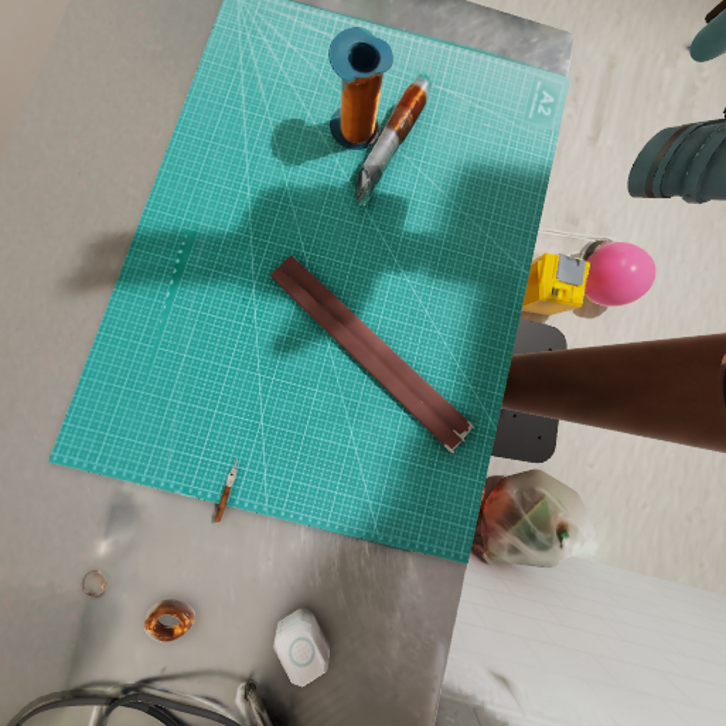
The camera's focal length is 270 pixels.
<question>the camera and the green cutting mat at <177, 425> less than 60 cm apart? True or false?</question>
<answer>true</answer>
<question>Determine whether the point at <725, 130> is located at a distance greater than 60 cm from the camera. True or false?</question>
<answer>false</answer>
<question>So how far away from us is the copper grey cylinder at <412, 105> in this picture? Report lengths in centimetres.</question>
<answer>roughly 28.9 cm</answer>
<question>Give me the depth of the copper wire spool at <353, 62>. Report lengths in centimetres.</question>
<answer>roughly 24.9 cm</answer>
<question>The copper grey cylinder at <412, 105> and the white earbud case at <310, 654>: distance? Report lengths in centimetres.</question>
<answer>roughly 57.5 cm</answer>
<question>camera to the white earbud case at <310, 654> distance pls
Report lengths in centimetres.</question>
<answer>roughly 26.4 cm</answer>
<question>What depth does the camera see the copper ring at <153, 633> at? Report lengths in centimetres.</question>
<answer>roughly 25.4 cm</answer>
